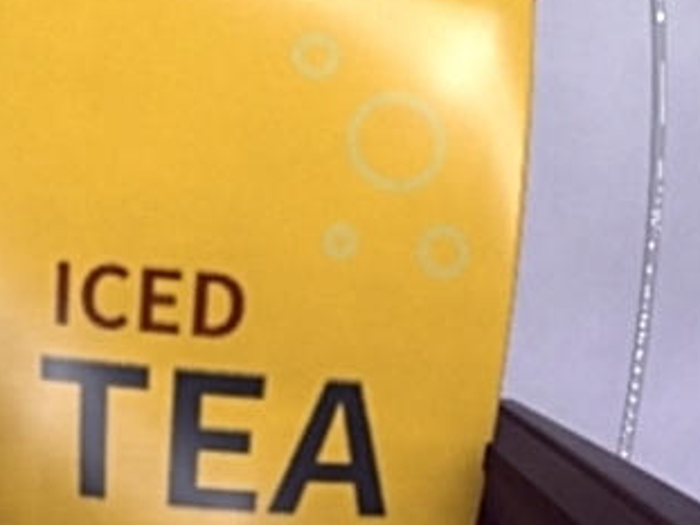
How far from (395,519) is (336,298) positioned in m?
0.026

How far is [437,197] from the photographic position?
78mm

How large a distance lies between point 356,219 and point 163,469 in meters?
0.034

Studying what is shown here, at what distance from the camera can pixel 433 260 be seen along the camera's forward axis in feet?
0.258

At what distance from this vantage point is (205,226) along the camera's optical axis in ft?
0.242

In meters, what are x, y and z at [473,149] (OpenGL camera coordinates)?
(0.013, 0.012, -0.079)

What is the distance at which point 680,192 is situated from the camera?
0.736ft

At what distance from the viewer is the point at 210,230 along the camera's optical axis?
0.243 ft

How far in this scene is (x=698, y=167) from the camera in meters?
0.225

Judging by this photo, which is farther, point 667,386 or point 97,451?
point 667,386

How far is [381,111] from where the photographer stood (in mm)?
77

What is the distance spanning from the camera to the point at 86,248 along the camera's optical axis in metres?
0.072

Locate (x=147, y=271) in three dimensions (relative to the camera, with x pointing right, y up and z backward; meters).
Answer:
(-0.020, -0.001, -0.073)
